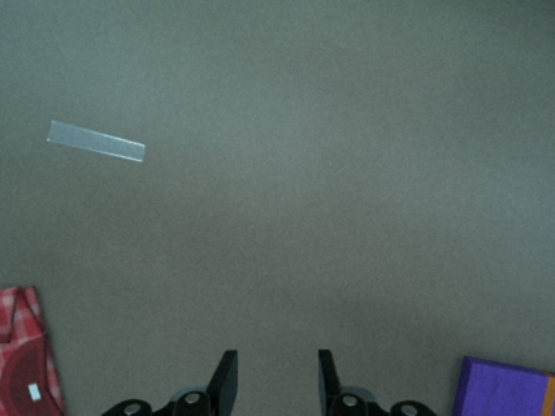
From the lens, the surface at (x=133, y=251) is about 0.44 m away.
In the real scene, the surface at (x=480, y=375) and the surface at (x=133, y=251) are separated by 0.51 m, point to point.
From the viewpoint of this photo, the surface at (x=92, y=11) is 0.43 m away.
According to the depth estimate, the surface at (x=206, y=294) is 0.44 m from the camera.
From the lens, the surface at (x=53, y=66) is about 0.44 m away.
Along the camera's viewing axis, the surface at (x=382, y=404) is 0.44 m out.
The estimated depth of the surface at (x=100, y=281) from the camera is 0.44 m.
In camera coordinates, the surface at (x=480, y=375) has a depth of 0.41 m.
